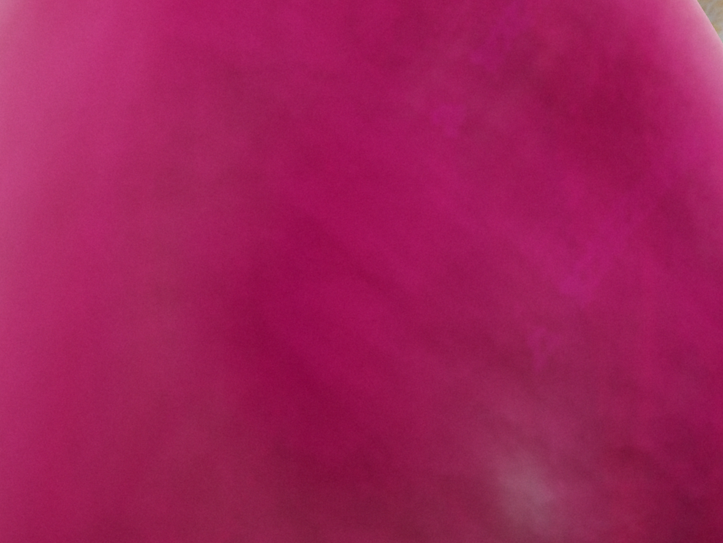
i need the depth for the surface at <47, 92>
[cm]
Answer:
Somewhere near 3.1 cm.
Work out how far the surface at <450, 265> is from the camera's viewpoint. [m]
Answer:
That's 0.028 m.
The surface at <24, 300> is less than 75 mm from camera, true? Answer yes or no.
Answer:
Yes.
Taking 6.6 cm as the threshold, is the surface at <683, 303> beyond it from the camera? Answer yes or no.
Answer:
No.
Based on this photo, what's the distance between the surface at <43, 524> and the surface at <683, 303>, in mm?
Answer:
Roughly 29 mm.
